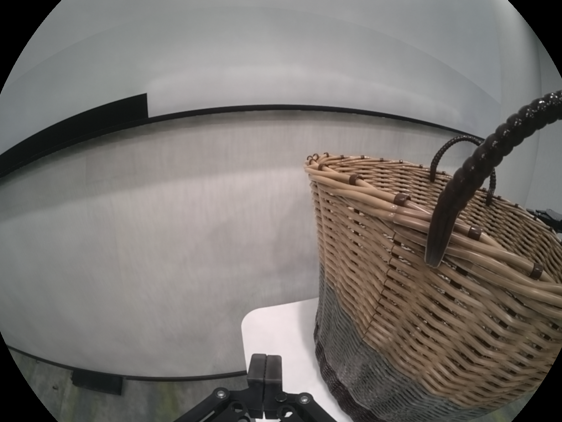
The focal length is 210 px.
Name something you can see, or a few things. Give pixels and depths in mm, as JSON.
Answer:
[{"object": "clothes basket", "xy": [361, 331], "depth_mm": 156}, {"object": "black rectangular block", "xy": [117, 382], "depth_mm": 531}]

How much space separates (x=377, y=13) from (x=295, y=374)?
0.750 meters

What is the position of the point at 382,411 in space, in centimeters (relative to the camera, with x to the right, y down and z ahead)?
(11.7, 23.3, 14.7)

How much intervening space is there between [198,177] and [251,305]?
0.378m

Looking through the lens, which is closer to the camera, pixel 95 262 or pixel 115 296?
pixel 95 262

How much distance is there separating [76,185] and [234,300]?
1.588 feet

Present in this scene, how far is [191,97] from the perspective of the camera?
301 millimetres

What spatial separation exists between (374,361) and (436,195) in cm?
31.6

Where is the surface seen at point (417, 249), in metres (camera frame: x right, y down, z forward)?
(0.074, 0.021, 0.098)

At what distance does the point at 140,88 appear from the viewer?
0.264m

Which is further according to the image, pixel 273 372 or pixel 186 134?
pixel 186 134

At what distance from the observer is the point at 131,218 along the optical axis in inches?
14.47

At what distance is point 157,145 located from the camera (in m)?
0.332

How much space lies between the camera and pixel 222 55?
283mm

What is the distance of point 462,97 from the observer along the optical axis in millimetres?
443

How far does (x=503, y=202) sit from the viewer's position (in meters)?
0.218

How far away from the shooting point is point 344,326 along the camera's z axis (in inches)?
7.48
